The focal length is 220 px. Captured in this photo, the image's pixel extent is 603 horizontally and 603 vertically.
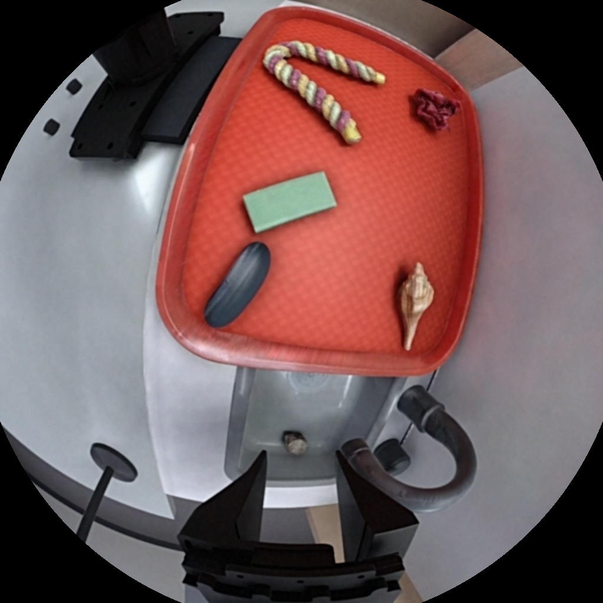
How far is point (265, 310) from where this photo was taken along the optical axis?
170 mm

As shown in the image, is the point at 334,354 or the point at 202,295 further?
the point at 334,354

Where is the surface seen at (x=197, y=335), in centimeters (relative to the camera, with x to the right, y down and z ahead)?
(-7.8, 2.5, 15.4)

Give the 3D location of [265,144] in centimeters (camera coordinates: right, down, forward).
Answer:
(-2.8, -12.3, 14.4)

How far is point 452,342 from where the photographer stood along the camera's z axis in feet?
0.677

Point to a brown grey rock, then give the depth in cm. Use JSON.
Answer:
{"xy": [298, 446], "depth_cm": 25.9}

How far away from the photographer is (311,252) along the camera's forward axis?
0.553 feet

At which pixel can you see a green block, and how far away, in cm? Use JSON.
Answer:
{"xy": [299, 191], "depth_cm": 14.4}

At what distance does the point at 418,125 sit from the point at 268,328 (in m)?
0.259

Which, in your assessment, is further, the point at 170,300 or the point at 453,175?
the point at 453,175

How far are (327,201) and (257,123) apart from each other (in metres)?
0.090

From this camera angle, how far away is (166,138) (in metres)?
0.123

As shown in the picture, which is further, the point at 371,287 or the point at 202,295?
the point at 371,287

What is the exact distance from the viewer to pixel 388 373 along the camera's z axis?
0.623 feet

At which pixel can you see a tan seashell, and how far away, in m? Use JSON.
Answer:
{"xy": [410, 297], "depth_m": 0.171}

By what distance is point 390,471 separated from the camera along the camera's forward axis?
197mm

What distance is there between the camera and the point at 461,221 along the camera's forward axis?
194 mm

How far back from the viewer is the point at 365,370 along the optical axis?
0.183 m

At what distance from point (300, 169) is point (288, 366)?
6.06 inches

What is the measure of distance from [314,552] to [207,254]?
7.14 inches

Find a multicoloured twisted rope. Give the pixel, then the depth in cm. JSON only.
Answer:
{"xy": [285, 49], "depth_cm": 11.0}
